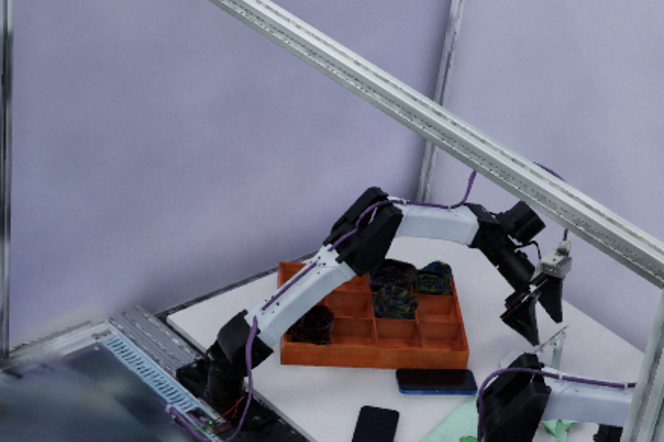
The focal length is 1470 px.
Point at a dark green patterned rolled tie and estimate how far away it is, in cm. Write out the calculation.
Position in the image: (387, 303)
Edge pixels: (371, 301), (418, 301)
Size in the image = 418 − 371 = 47 px
Real size ≈ 8.8 cm
Distance = focal length × real size ÷ size in the image = 1470 × 8.8 ÷ 47 = 275.2 cm
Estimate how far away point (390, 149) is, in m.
3.115
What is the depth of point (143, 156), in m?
2.612
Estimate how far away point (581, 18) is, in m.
2.839
